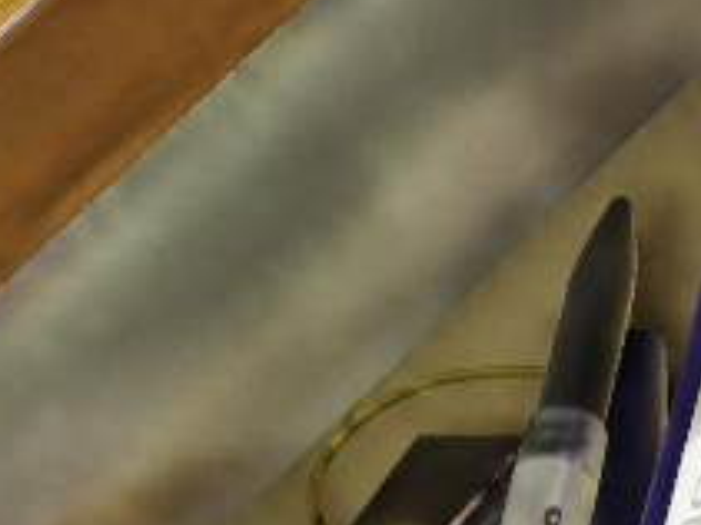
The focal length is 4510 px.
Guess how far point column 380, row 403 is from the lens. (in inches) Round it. 20
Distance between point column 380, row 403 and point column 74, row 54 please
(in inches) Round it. 6
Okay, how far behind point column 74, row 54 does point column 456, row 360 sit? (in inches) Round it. 6
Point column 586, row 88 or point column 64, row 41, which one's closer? point column 64, row 41
